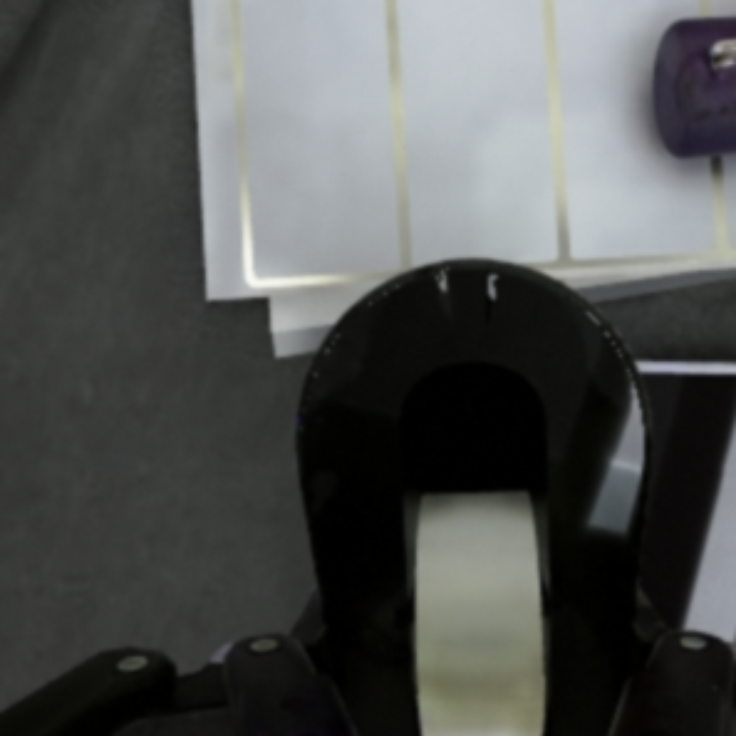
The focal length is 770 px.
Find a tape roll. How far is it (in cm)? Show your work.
Position in the image: (457, 538)
Endpoints: (394, 615), (562, 615)
Size in the image = 562 - 394 = 168 px
Physical size: about 3.0 cm
Depth = focal length * physical size / size in the image = 770 * 3.0 / 168 = 13.8 cm
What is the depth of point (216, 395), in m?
0.25
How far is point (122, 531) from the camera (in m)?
0.24
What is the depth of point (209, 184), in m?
0.24
